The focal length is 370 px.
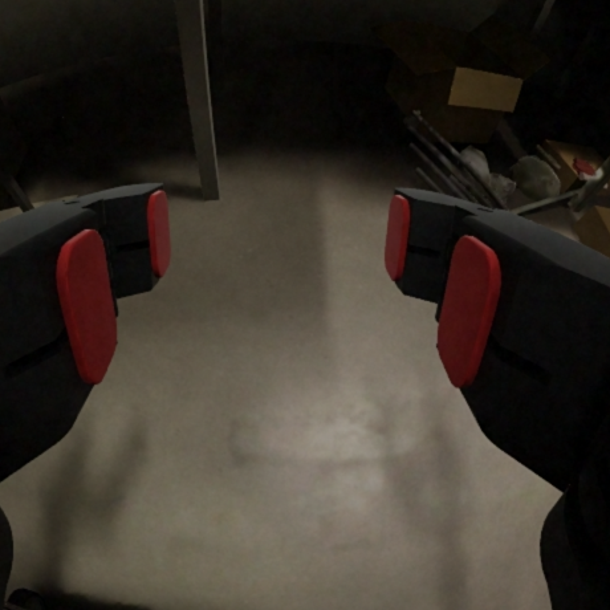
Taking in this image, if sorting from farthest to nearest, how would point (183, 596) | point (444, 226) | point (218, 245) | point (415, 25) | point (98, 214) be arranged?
point (415, 25), point (218, 245), point (183, 596), point (444, 226), point (98, 214)

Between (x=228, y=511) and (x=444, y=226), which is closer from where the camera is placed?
(x=444, y=226)

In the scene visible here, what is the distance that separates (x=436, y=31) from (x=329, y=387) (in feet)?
5.010

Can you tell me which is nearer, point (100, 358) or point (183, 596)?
point (100, 358)

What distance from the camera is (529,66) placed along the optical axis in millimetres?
1057

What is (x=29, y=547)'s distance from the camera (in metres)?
0.597

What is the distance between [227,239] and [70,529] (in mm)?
898

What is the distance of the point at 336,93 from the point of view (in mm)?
1424

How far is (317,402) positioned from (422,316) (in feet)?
1.264

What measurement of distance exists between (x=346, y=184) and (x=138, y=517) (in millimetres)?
1143

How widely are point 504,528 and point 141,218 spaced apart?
3.535 feet

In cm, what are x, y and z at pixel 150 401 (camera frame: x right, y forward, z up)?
(-37.4, 81.5, -23.2)

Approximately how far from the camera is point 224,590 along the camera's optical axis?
2.109 feet

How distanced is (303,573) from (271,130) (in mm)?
1394

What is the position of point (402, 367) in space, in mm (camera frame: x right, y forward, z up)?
(255, 925, -162)

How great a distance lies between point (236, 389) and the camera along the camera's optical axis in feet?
2.805

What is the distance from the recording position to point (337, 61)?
1.569 meters

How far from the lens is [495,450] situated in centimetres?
85.2

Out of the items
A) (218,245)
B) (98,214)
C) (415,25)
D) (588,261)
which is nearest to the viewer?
(588,261)

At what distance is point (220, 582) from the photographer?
651 mm

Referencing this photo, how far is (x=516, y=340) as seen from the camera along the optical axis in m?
0.063

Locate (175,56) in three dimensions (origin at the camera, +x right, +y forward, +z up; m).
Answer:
(-0.635, 1.492, 1.274)

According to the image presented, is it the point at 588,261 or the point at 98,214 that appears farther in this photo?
the point at 98,214
